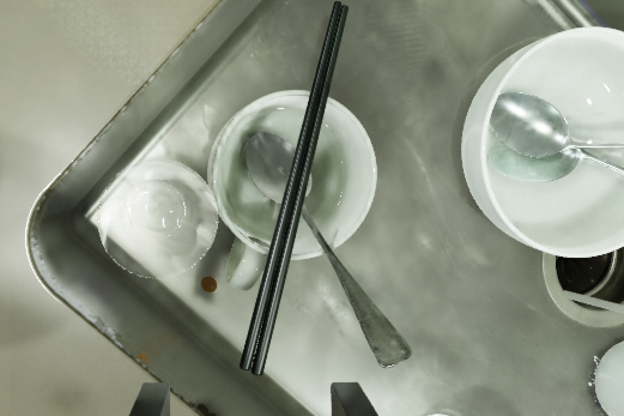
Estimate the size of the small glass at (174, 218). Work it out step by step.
Physical span ≈ 7.6 cm
Endpoints: (97, 218), (217, 218)
Apparent span = 217 - 97 = 120 px
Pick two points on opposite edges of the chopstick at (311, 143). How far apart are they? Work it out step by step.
Physical span ≈ 24.2 cm
Endpoints: (256, 375), (345, 4)
Apparent span = sqrt((345 - 256)^2 + (375 - 4)^2) = 382 px
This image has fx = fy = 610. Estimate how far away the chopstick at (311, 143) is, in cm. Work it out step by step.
Distance from the camera = focal length * physical span / apparent span = 610 * 24.2 / 382 = 38.6 cm
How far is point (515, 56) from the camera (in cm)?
43.3
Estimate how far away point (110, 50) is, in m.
0.274
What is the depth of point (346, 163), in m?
0.444
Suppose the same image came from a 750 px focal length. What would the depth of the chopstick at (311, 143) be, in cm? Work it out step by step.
Distance from the camera = focal length * physical span / apparent span = 750 * 24.2 / 382 = 47.5 cm
